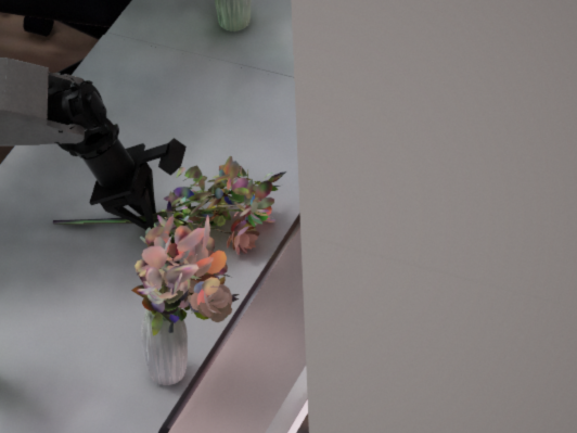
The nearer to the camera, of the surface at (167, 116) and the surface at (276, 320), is the surface at (276, 320).
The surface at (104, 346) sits 341 centimetres from the camera.
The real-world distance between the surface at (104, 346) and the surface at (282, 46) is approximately 70 centimetres.
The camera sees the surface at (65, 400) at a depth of 333 centimetres.
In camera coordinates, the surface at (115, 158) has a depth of 348 centimetres.
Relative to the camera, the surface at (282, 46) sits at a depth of 390 centimetres.
